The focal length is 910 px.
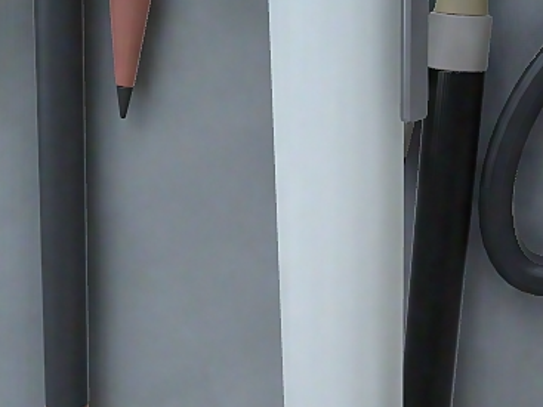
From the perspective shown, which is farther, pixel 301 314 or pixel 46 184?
pixel 46 184

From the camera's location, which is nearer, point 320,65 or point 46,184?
point 320,65

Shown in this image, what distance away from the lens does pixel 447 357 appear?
5.84 inches

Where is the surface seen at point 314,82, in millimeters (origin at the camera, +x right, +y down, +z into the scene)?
(3, -9, 71)

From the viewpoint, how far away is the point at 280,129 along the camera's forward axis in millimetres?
75

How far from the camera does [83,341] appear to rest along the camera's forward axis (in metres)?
0.157

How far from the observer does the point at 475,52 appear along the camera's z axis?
0.441 ft

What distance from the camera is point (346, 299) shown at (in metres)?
0.076

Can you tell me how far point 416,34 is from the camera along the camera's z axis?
70 mm

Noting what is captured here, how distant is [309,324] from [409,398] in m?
0.080

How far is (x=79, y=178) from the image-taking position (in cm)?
14.9

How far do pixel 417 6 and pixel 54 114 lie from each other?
0.087 metres

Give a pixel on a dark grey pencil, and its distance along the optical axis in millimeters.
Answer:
(62, 163), 147 millimeters

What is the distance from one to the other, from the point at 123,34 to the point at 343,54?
7.8cm

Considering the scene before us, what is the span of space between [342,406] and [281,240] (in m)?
0.015

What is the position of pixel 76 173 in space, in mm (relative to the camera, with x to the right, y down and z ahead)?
(-31, -5, 148)

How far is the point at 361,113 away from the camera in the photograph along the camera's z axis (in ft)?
0.235
